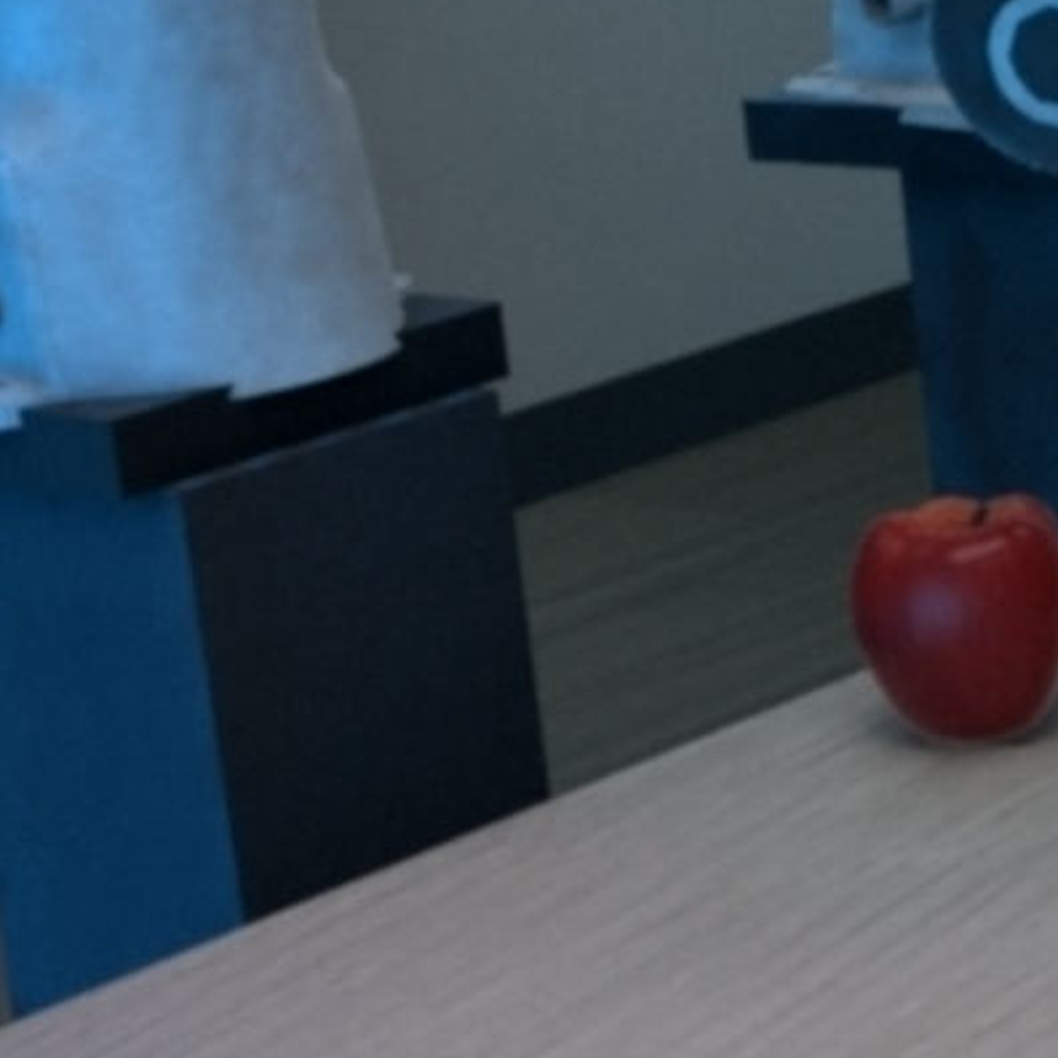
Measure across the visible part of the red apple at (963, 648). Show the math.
Real size ≈ 8.2 cm
Opposite edges: (963, 499), (963, 742)
Apparent size = 742 − 499 = 243 px
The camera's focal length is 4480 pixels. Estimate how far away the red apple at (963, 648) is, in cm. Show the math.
Distance from the camera = focal length × real size / apparent size = 4480 × 8.2 / 243 = 151.2 cm
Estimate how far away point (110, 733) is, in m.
1.492
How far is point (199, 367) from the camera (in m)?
1.453
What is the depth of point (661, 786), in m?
1.465
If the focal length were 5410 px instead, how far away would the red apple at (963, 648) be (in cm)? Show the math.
Distance from the camera = focal length × real size / apparent size = 5410 × 8.2 / 243 = 182.6 cm
